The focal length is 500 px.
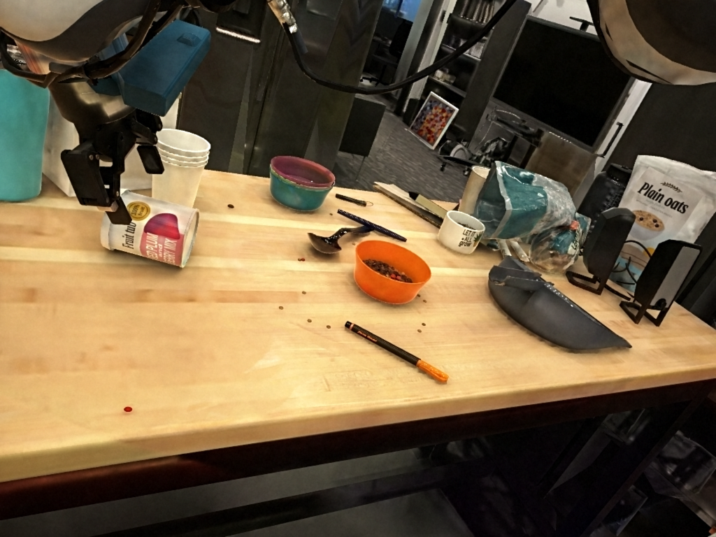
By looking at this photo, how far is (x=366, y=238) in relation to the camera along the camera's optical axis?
2.972 ft

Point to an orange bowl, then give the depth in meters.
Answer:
[385,253], 0.804 meters

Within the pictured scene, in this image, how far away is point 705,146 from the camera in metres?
1.34

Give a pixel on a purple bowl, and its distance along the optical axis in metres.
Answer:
(314, 175), 0.970 metres

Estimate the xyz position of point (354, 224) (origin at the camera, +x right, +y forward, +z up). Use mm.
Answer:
(-7, 941, 82)

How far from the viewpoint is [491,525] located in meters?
1.55

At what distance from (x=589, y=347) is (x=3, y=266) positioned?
797 mm

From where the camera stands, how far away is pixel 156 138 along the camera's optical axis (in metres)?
0.59

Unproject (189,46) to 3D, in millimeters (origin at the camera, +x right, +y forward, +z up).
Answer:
(-161, 482, 212)

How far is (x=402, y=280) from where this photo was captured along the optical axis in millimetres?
780

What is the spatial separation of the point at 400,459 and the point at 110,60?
170.0 cm

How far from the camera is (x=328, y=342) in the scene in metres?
0.62

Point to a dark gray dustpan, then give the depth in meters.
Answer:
(528, 290), 0.777 meters

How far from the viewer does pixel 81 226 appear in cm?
65.9

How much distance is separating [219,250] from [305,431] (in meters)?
0.31

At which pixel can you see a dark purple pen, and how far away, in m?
(379, 228), 0.934 m

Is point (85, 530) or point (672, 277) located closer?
point (672, 277)

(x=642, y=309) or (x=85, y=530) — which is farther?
(x=85, y=530)

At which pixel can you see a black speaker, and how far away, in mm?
[653,285], 937 mm

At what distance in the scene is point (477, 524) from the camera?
154.1cm

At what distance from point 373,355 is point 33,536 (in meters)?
1.13

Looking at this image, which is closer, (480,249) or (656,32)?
(656,32)
